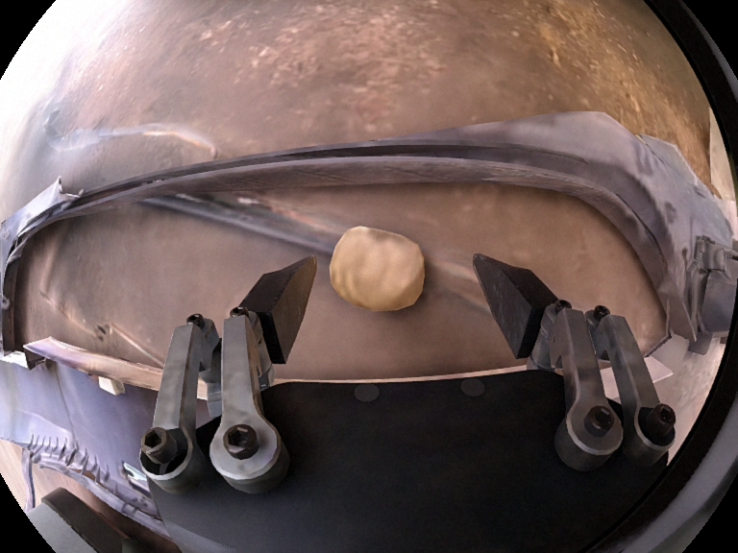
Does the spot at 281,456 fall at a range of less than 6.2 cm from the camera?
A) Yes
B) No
A) Yes
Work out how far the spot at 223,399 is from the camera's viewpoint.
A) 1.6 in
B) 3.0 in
A) 1.6 in
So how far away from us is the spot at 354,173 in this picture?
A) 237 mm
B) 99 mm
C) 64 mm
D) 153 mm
D) 153 mm
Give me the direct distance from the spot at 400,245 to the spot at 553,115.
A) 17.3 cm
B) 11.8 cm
B) 11.8 cm
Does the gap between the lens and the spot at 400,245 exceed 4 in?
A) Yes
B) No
A) Yes
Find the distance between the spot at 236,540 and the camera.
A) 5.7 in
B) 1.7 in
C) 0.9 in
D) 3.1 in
C) 0.9 in
